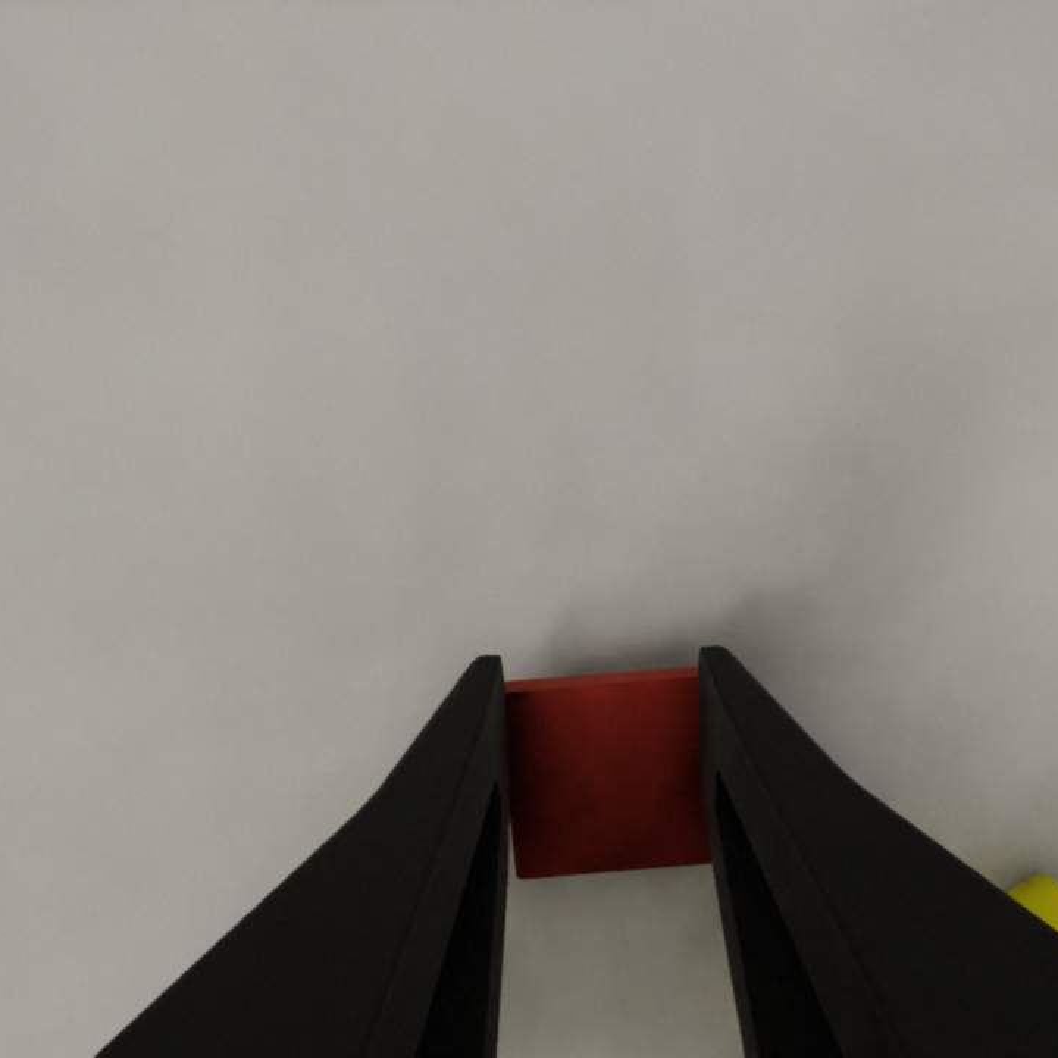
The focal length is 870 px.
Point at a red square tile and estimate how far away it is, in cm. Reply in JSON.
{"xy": [589, 797], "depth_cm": 11.0}
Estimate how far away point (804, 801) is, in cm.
7.0
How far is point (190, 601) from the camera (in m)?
0.134
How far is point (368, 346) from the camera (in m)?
0.130
